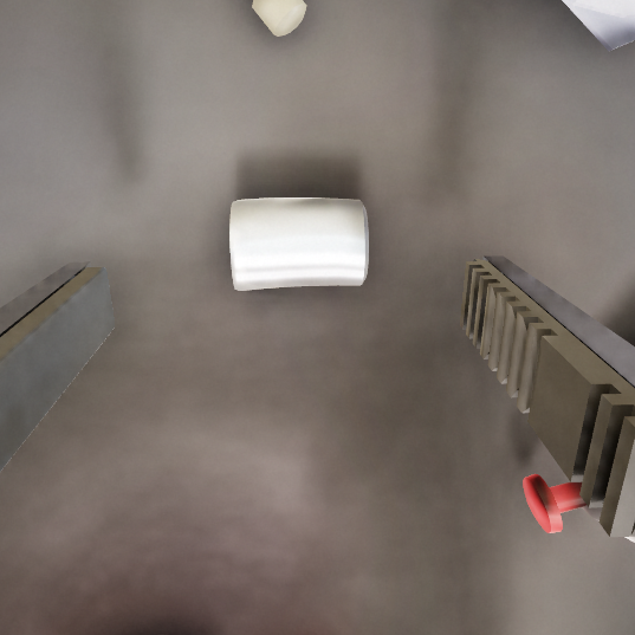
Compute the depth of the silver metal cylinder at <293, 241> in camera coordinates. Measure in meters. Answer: 0.112
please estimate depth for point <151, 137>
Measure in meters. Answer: 0.125
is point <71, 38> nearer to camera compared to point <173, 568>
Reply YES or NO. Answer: YES
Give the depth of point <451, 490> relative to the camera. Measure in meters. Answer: 0.142
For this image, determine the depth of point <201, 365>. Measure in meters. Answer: 0.134
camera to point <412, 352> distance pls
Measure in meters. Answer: 0.136
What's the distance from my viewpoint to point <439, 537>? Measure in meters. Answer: 0.144
